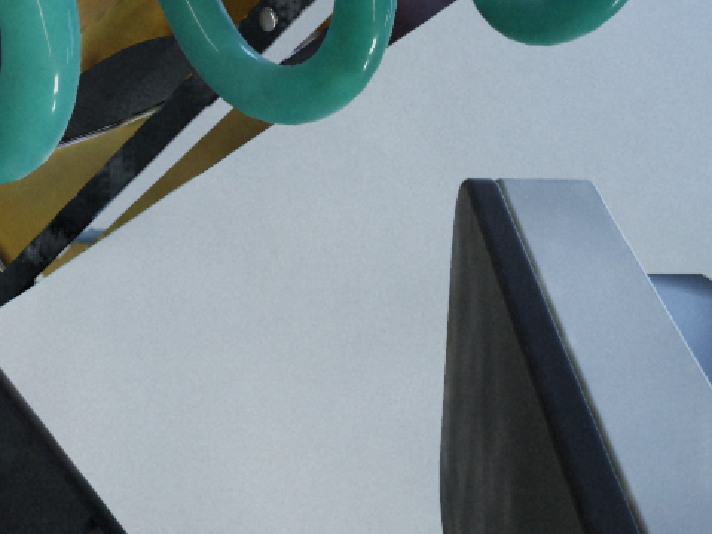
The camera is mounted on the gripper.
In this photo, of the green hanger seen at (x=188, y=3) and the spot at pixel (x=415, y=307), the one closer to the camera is the green hanger seen at (x=188, y=3).
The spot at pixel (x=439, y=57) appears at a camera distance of 1.203 m.
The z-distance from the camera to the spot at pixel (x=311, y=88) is 0.184 m.
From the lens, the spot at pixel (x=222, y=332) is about 0.958 m away.
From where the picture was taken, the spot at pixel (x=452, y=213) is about 1.138 m away.
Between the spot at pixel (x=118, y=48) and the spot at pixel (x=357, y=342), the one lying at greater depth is the spot at pixel (x=118, y=48).
